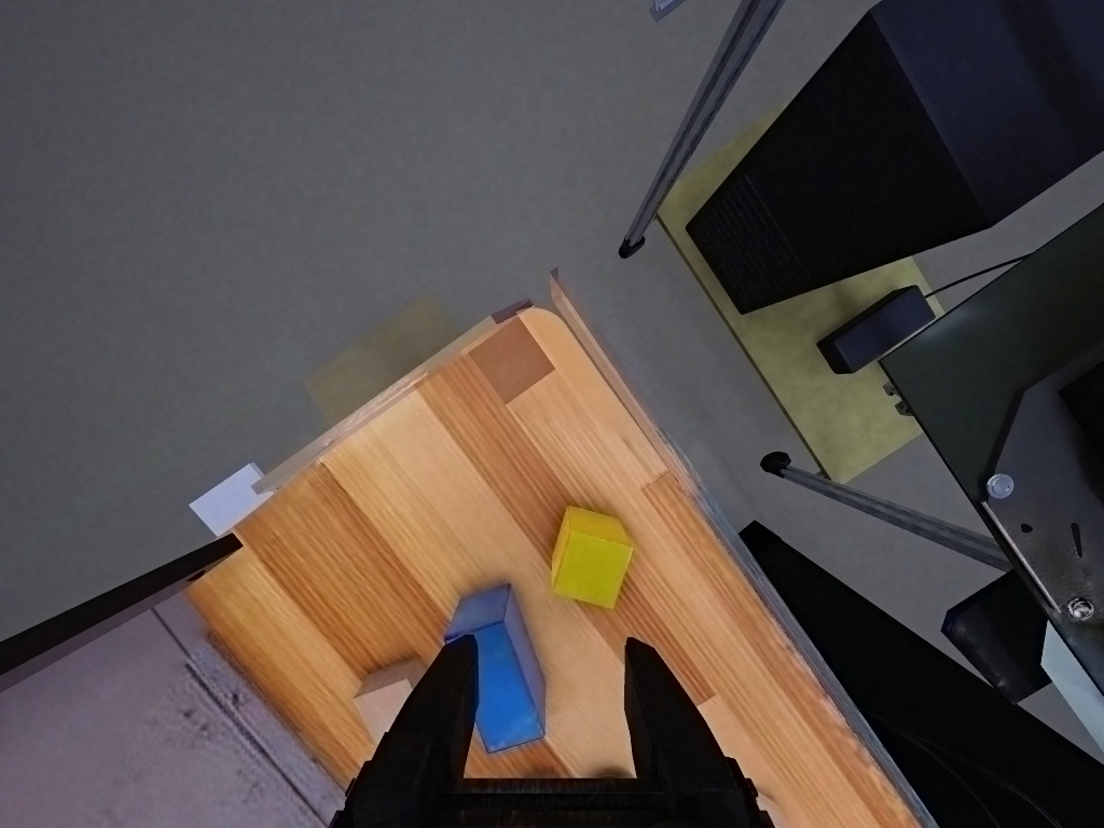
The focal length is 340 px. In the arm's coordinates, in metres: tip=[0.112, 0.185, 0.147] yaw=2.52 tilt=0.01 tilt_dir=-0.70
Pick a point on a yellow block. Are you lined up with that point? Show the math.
Yellow block: at (591, 543)
Going straight down, the gripper lands at: (552, 581)
Gap right in the picture ≈ 0.017 m
Gap up in the picture ≈ 0.035 m
Picture right, in the arm's axes = (cos(yaw), sin(yaw)) = (cos(2.52), sin(2.52)) = (-0.813, 0.582)
Picture up, in the arm's axes = (-sin(yaw), cos(yaw)) = (-0.582, -0.813)
Move = gap right * picture right + gap up * picture up = 0.017 * (-0.813, 0.582) + 0.035 * (-0.582, -0.813) = (-0.034, -0.019) m
Target = tip + move = (0.112, 0.185) + (-0.034, -0.019) = (0.078, 0.166) m
Distance to move = sqrt((-0.034)^2 + (-0.019)^2) = 0.039 m
Lined up (within 0.02 m)? 0.039 >= 0.02, so no
